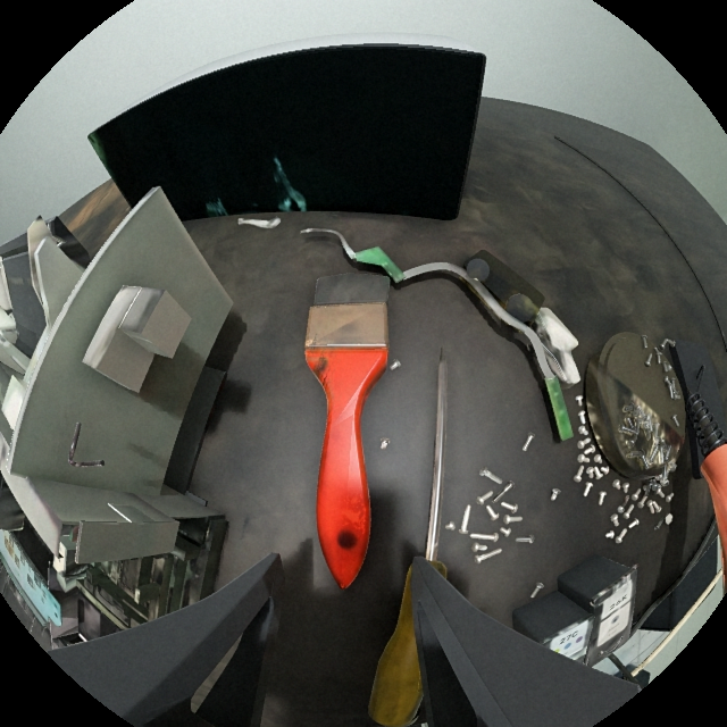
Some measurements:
Question: What is the distance between point column 454, row 50 and the round magnetic dish at column 628, row 400, measured point to point, in mm?
Answer: 237

Question: What is the distance between the curved green-ended strip at column 557, row 403 and point column 124, row 290, measured point to point, in mm?
Answer: 211

Question: What is the distance between point column 211, row 381 and the black ink cartridge at column 585, row 588, measured point to point, in mm?
Answer: 247

Question: What is the distance between point column 341, row 64 and point column 489, row 493, measured point to point, in mm?
Answer: 266

Question: What is the distance between point column 308, row 148 and point column 368, row 339, measured point to point, in mm?
Answer: 155

Question: From this vantage point, how far off is the round magnetic dish at column 628, row 400, in mm?
Answer: 132

Question: Pick the farther one: point column 211, row 381 or the curved green-ended strip at column 557, row 403.
Answer: point column 211, row 381

